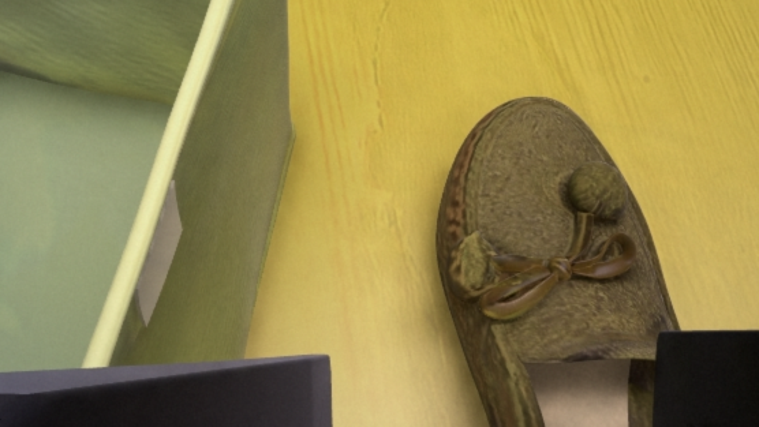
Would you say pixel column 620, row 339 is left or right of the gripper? right
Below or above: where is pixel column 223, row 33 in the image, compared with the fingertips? above
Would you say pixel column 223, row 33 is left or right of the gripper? left
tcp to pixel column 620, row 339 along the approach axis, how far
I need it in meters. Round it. about 0.19 m
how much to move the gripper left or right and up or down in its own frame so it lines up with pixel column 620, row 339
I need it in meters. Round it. 0.06 m to the right and 0.07 m down
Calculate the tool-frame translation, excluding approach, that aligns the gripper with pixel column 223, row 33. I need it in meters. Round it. 0.07 m to the left and 0.04 m up
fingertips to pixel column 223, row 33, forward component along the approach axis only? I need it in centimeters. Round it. about 15 cm
